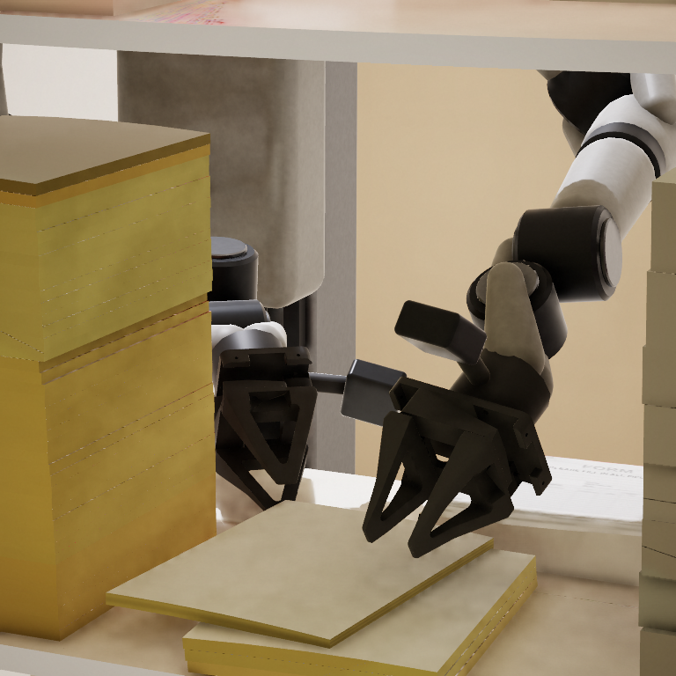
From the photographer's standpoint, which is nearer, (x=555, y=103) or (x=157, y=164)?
(x=157, y=164)

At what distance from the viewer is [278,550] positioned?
5.495 feet

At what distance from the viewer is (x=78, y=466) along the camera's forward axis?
1606 mm

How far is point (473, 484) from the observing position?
5.250 feet

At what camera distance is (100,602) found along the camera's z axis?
64.95 inches

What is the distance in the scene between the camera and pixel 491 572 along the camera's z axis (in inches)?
65.47

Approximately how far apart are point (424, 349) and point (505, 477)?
9.6 centimetres

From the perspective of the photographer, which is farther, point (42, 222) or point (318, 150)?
point (318, 150)

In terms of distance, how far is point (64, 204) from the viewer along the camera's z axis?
1559 millimetres

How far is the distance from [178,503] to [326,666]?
252mm

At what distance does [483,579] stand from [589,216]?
25.0 centimetres

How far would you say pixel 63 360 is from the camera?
1.58m

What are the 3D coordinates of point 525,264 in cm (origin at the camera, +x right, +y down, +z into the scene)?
(12.3, -4.8, 168.9)

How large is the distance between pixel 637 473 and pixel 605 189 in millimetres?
212

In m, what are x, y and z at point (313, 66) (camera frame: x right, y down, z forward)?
(-0.021, -0.230, 2.188)

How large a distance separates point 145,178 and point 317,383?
0.29 metres

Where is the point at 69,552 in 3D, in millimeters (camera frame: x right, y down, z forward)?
(-167, 133, 1605)

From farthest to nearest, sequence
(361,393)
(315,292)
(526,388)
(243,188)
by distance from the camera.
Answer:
1. (315,292)
2. (243,188)
3. (361,393)
4. (526,388)

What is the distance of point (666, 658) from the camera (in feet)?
4.69

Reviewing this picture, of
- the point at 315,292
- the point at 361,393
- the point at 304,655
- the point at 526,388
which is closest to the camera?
the point at 304,655

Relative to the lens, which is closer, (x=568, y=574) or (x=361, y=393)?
(x=568, y=574)

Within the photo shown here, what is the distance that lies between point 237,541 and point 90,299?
0.670ft

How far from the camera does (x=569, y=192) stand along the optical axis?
176.2 cm
